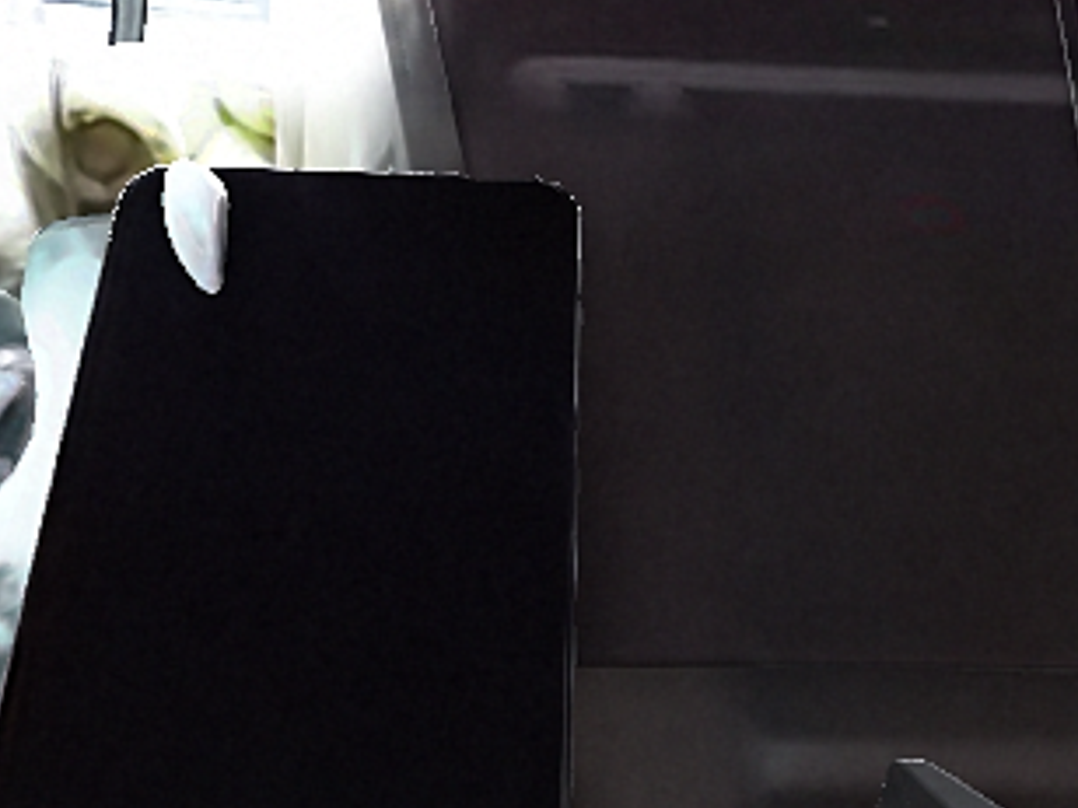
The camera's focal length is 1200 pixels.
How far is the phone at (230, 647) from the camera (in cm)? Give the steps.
Real size ≈ 7.8 cm
Edge pixels: (14, 636), (573, 667)
Size in the image = sqrt((573 - 14)^2 + (667 - 636)^2) = 560 px
Distance from the camera = focal length * real size / size in the image = 1200 * 7.8 / 560 = 16.7 cm
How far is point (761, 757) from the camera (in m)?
0.181
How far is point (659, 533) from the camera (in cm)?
18.8
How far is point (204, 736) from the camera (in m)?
0.161
